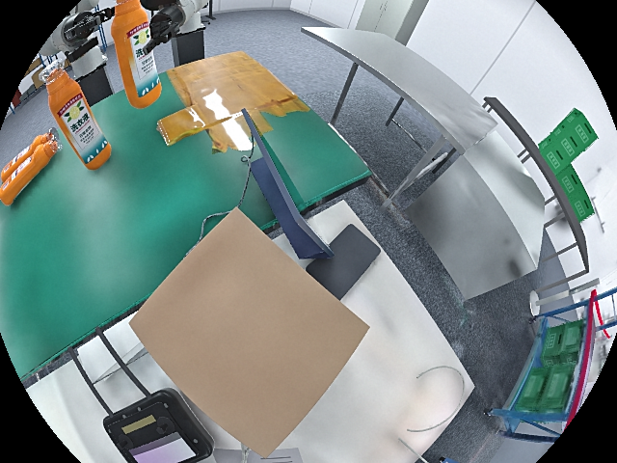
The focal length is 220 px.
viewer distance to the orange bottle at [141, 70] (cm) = 29
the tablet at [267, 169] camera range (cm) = 43
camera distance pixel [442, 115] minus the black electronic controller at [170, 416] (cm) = 65
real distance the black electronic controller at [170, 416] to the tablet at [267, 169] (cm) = 48
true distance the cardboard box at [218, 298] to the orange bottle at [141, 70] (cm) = 49
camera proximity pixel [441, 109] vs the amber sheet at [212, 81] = amber sheet at [212, 81]
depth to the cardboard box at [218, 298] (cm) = 23
